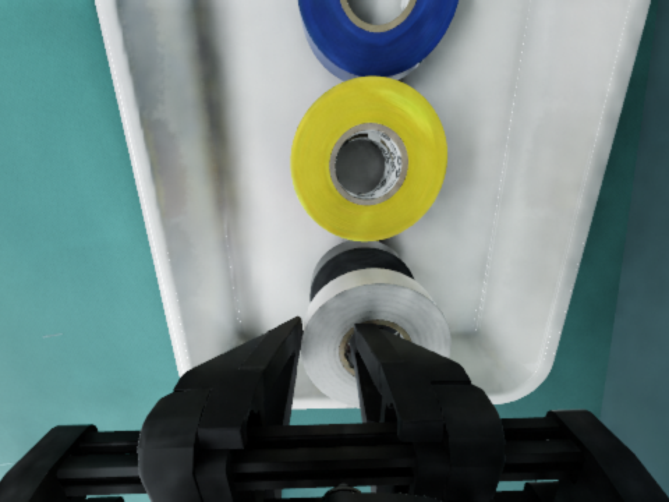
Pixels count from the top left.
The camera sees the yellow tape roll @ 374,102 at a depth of 13 cm.
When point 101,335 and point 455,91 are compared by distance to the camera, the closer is point 455,91.
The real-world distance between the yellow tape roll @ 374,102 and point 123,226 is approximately 16 cm.
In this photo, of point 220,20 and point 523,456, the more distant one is point 220,20.
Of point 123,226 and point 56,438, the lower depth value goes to point 56,438.
